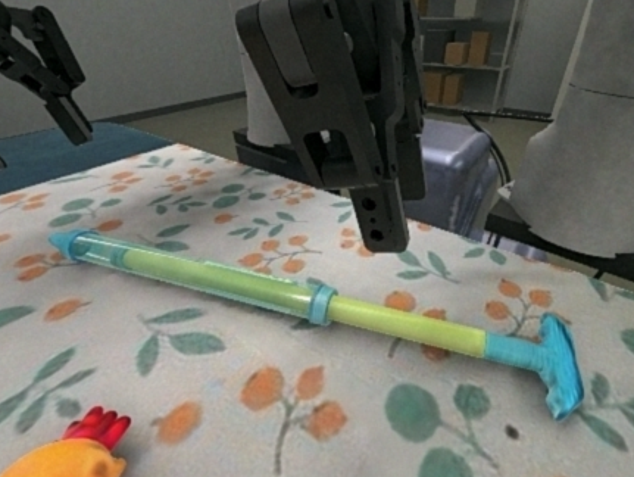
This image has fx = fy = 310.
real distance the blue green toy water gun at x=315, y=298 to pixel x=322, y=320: 0.017 meters
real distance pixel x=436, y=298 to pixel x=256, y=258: 0.183 meters
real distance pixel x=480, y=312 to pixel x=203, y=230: 0.310 meters
